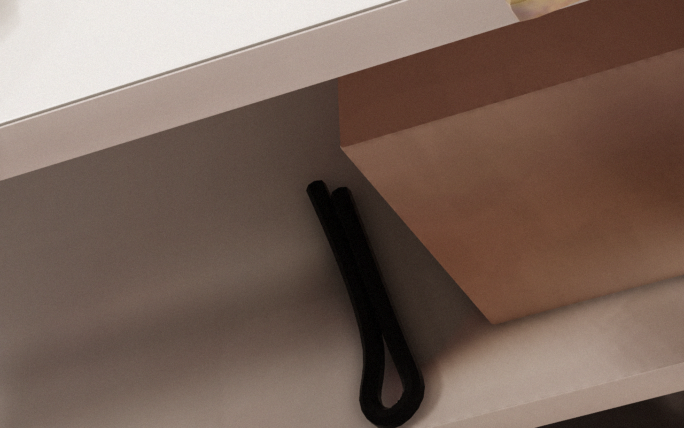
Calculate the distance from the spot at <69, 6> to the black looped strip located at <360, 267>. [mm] Best guess: 219 millimetres.
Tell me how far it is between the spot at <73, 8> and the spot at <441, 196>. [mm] Somewhere around 150 millimetres.
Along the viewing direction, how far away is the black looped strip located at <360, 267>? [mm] Around 847 millimetres.
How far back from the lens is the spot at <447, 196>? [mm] I'd say 760 millimetres.
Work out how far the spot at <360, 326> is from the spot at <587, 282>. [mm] Somewhere around 77 millimetres.
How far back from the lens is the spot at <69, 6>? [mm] 652 millimetres from the camera.
